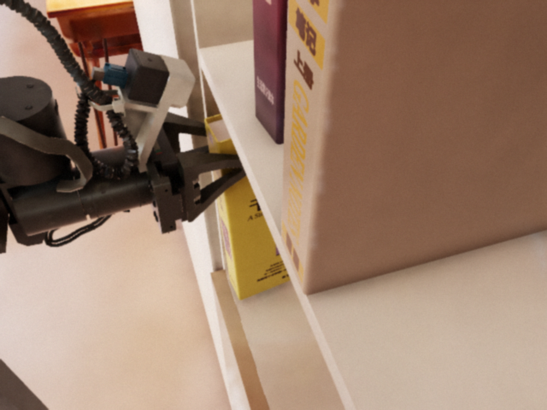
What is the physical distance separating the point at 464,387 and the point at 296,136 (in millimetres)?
141

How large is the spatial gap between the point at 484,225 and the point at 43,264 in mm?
1595

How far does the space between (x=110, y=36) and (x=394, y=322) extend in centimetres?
131.7

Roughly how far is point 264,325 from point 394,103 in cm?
48.7

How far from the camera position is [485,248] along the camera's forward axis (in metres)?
0.279

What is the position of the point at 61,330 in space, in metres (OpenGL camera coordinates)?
(-0.629, -0.371, -1.428)

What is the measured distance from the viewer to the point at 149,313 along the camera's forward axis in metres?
1.467

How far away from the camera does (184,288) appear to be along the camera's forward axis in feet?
5.009

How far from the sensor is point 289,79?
0.196 m

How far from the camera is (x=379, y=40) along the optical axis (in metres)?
0.152

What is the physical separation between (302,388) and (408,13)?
19.63 inches

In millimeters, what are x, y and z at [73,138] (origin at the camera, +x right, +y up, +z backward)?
(-835, 276, -2008)

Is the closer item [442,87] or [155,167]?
[442,87]

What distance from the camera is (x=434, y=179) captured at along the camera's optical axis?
0.216m

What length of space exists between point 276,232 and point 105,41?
4.369 feet

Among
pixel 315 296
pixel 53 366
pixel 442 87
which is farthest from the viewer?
pixel 53 366

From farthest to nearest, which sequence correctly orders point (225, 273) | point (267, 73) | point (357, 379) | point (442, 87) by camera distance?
point (225, 273) > point (267, 73) > point (357, 379) > point (442, 87)

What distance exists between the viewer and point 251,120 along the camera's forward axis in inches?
14.02

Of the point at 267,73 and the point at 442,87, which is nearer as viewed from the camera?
the point at 442,87

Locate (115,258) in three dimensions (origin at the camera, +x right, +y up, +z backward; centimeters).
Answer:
(-52.4, -17.8, -160.2)

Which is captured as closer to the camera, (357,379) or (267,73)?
(357,379)

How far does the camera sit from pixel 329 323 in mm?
246

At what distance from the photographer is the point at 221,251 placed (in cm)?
65.6
